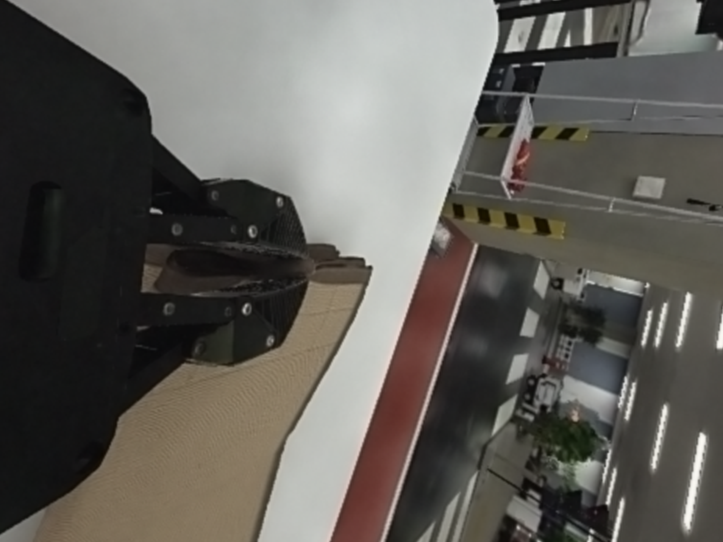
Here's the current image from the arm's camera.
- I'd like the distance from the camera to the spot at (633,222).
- 145.7 centimeters
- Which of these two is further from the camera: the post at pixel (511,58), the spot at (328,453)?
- the post at pixel (511,58)
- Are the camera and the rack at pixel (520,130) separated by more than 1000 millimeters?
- yes
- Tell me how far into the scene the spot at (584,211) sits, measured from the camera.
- 160.7 centimeters
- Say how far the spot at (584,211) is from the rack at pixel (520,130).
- 60.0 centimeters
